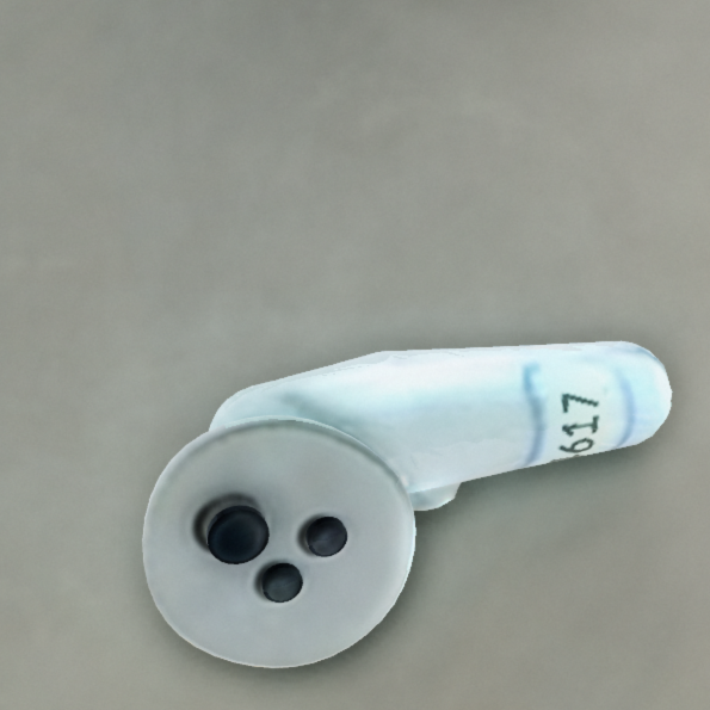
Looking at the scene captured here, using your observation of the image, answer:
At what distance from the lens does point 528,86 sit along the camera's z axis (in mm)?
302

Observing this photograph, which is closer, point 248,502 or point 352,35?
point 248,502

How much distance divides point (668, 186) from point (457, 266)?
68 mm

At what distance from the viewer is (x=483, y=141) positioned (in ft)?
0.966

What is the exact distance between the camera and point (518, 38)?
30.8 cm

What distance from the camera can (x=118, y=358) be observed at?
0.266 metres

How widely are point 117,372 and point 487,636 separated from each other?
11.7 centimetres

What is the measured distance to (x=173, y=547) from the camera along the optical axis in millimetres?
214

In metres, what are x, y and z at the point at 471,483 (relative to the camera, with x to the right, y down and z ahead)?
(0.030, 0.033, 0.260)

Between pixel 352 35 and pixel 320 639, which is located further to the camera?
pixel 352 35

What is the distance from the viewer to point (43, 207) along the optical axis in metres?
0.280

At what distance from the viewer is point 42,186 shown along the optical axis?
28.2 cm

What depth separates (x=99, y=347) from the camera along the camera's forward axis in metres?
0.267

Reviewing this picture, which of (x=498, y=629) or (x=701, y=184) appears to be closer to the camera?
(x=498, y=629)

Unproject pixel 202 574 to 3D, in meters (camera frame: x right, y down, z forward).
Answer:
(-0.033, 0.048, 0.219)

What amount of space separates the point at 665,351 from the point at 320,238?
0.328 ft

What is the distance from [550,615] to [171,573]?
0.096 metres
